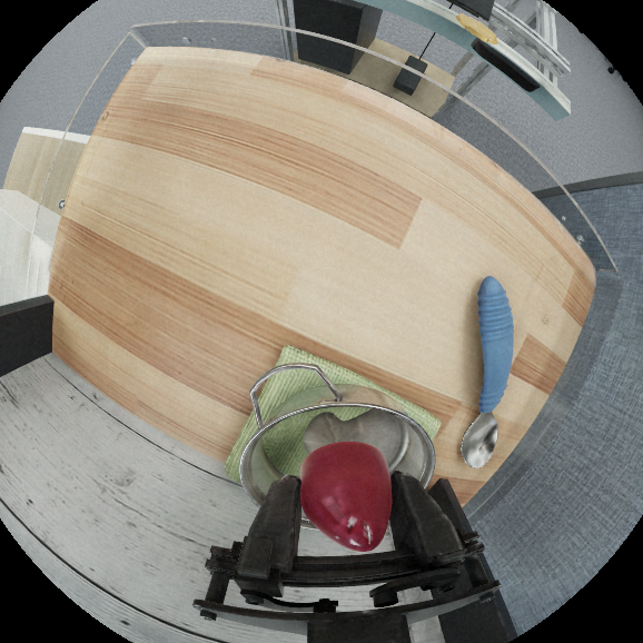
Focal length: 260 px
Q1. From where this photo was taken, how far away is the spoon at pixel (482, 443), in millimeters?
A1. 154mm.

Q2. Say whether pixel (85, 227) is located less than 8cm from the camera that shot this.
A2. No.

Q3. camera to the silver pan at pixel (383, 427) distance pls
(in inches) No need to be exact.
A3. 5in.

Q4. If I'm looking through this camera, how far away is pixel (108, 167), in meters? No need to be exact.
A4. 0.11m.

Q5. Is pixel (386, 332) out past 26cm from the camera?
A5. No.

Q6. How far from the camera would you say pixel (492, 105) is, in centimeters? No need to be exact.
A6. 57cm.

